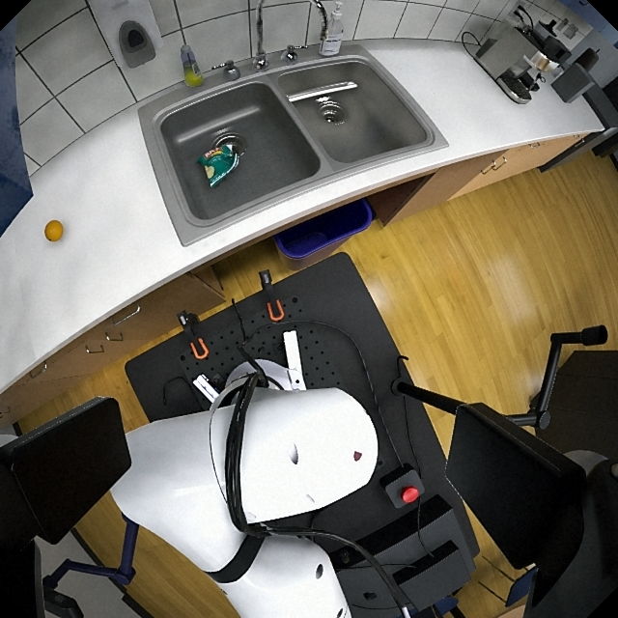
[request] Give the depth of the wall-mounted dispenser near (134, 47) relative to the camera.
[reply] 0.383 m.
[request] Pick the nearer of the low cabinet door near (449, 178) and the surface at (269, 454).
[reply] The surface at (269, 454).
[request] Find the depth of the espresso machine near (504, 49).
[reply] 0.640 m.
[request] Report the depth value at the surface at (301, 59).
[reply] 0.699 m.
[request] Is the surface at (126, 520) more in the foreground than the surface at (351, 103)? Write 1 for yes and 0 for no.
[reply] 1
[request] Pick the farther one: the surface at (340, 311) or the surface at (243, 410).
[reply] The surface at (340, 311).
